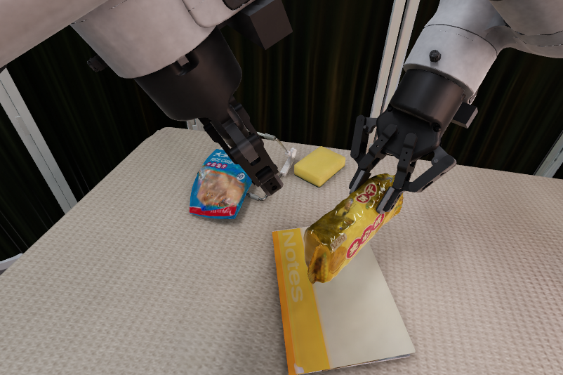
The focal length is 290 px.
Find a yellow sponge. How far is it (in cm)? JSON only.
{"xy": [325, 162], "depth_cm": 62.6}
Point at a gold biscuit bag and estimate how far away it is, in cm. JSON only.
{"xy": [321, 251], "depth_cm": 32.2}
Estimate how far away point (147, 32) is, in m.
0.171
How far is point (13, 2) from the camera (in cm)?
8.2
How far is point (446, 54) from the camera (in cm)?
30.9
